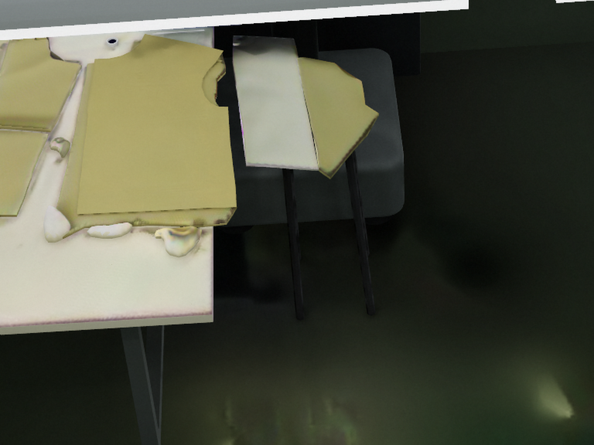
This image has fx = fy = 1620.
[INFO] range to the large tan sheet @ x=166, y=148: 3.92 metres.
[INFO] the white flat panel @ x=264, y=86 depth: 4.23 metres.
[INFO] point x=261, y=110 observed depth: 4.17 metres.
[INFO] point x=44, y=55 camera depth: 4.23 metres.
